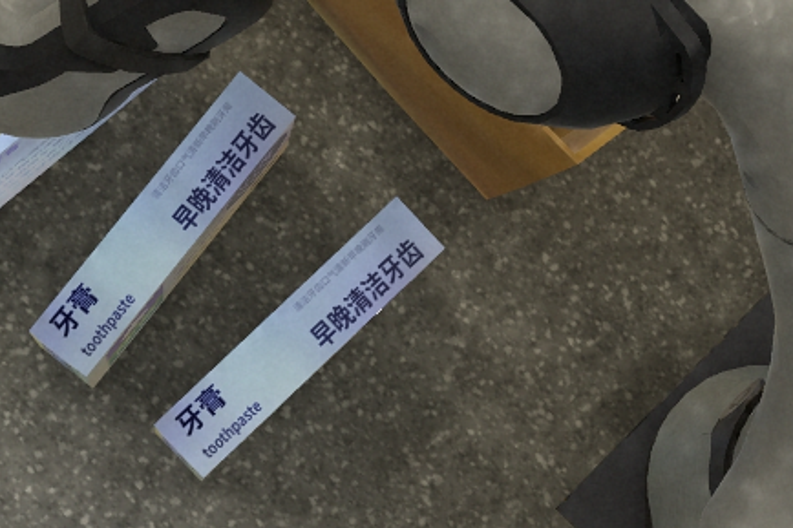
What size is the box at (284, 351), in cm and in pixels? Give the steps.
True size ≈ 23.1 cm
Edges: (175, 454), (421, 222)
Size in the image = sqrt((421 - 175)^2 + (454 - 222)^2) = 338 px
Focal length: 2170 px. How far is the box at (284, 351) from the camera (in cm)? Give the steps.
Depth = focal length * true size / size in the image = 2170 * 23.1 / 338 = 148.3 cm
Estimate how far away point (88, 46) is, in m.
0.977
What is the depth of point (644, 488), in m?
1.326
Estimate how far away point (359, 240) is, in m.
1.491
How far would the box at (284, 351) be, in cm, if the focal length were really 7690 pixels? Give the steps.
Depth = focal length * true size / size in the image = 7690 * 23.1 / 338 = 525.6 cm
